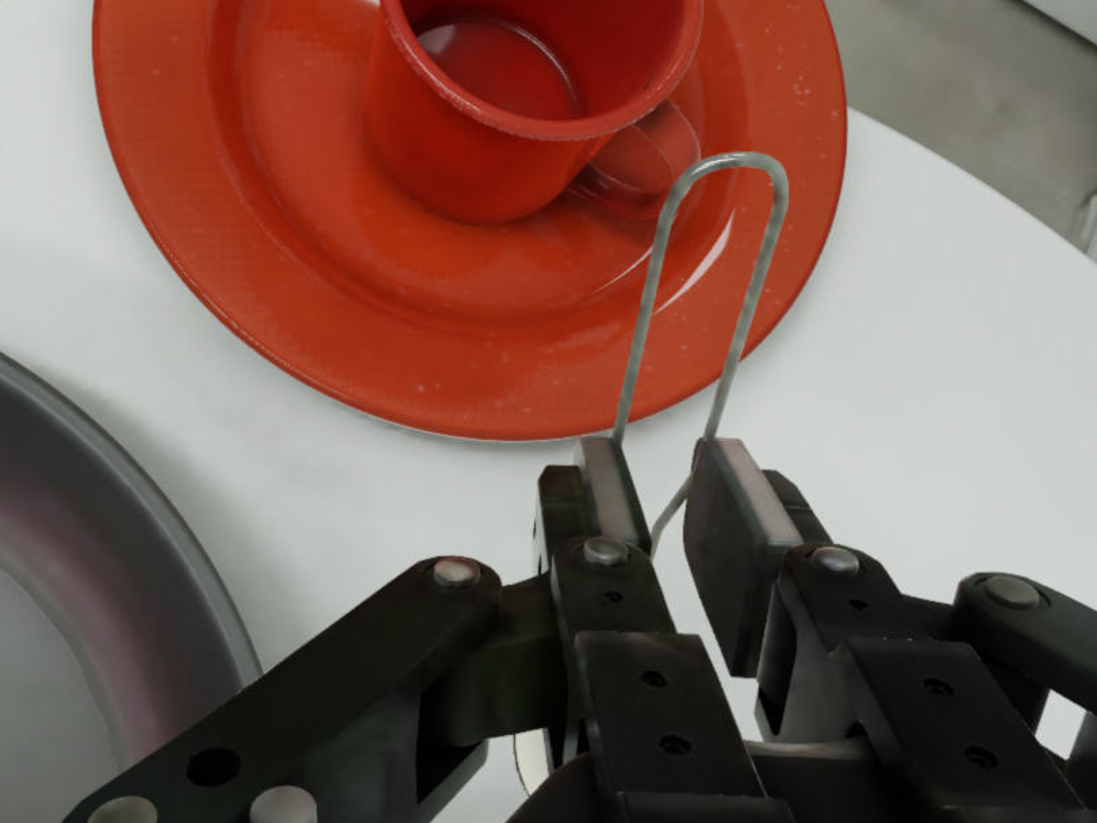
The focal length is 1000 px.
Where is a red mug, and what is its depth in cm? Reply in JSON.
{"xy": [459, 83], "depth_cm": 34.6}
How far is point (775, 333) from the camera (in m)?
0.363
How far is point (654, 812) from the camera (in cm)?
7.5
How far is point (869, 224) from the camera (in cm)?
38.0
